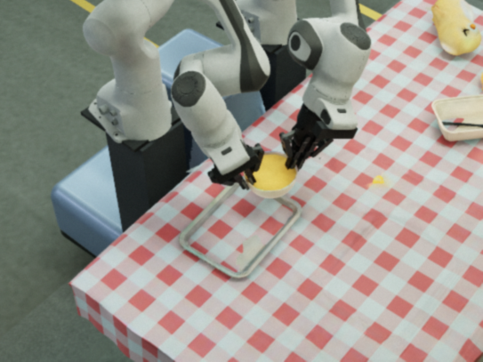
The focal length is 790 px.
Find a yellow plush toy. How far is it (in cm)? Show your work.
Pixel: (448, 11)
Opposite edges: (437, 32), (473, 17)
Size in the image = √((473 − 437)² + (32 − 17)²) = 39 px
Real size ≈ 10.1 cm
Depth = focal length × real size / size in the image = 790 × 10.1 / 39 = 204.6 cm
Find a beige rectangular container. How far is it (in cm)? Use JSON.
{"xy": [456, 108], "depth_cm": 193.1}
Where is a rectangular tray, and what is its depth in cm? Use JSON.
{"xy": [252, 246], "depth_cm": 169.6}
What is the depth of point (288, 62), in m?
2.226
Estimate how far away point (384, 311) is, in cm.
157.1
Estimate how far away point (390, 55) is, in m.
2.127
